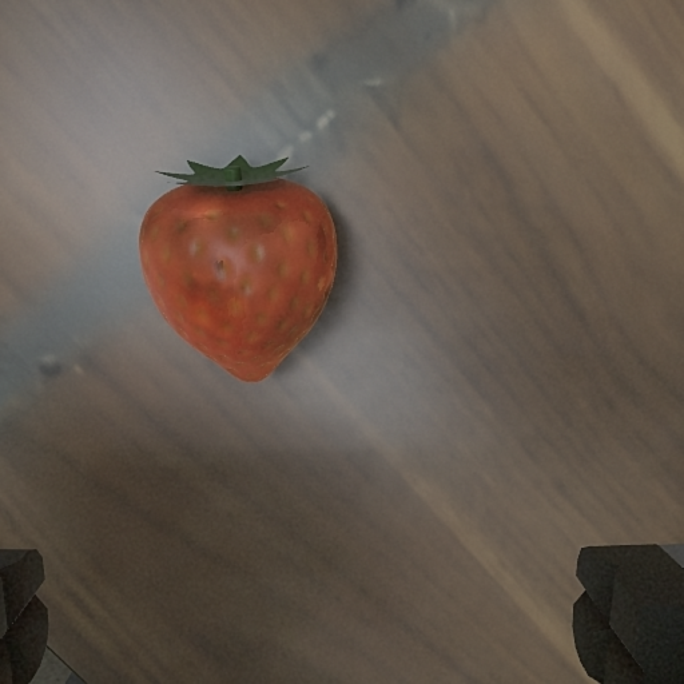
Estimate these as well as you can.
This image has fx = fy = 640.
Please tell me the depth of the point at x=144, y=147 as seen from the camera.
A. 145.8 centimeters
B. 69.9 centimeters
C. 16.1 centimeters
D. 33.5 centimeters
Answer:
C
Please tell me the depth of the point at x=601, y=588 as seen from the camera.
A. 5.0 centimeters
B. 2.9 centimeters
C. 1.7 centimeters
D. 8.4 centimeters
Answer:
D
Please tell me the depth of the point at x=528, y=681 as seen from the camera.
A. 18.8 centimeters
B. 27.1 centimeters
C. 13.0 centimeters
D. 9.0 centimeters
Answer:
A
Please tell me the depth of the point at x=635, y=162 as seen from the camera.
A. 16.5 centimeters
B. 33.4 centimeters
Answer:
A
